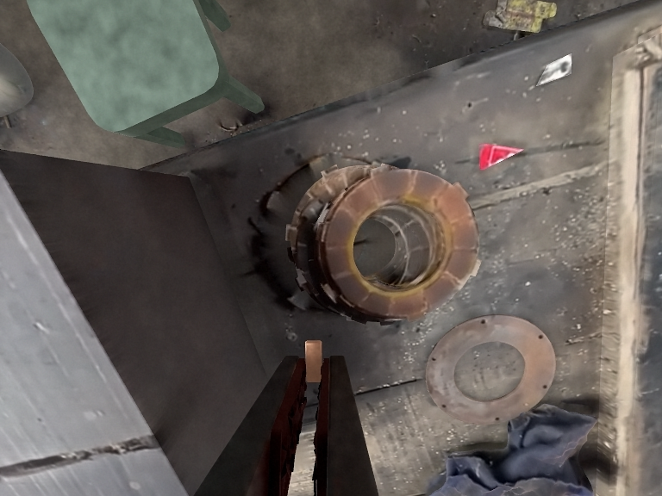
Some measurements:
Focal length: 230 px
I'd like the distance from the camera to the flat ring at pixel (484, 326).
18.2 centimeters.

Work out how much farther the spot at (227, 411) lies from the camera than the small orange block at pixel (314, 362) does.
5.9 centimeters.

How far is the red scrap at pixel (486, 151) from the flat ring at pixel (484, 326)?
13.1 centimeters.

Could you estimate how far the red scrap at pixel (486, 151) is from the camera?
15.1 centimeters.

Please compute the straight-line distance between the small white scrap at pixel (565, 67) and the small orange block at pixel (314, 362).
21.9 centimeters.

